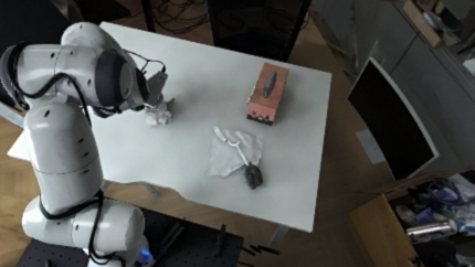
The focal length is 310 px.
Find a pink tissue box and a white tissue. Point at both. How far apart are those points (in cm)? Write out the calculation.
Pink tissue box: pixel (255, 111), depth ≈ 131.6 cm
White tissue: pixel (220, 152), depth ≈ 128.2 cm
Gap in the image plane ≈ 22.3 cm
Depth gap = 131.6 - 128.2 = 3.4 cm
Straight-line distance = √(gap in the image plane² + depth gap²) = √(22.3² + 3.4²) = 22.6 cm
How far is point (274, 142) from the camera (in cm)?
132.7
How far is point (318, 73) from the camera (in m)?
1.549
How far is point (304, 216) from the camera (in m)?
1.174
